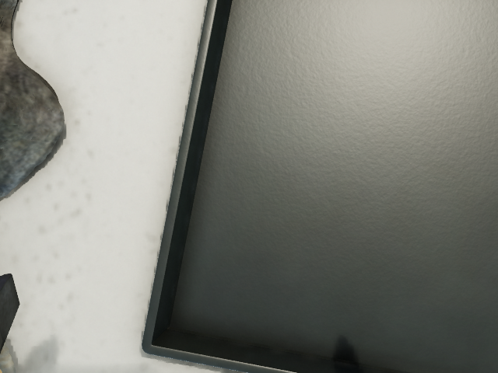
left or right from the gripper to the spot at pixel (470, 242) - right
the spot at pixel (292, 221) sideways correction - 0.009 metres to the right
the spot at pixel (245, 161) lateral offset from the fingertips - 0.008 metres to the left
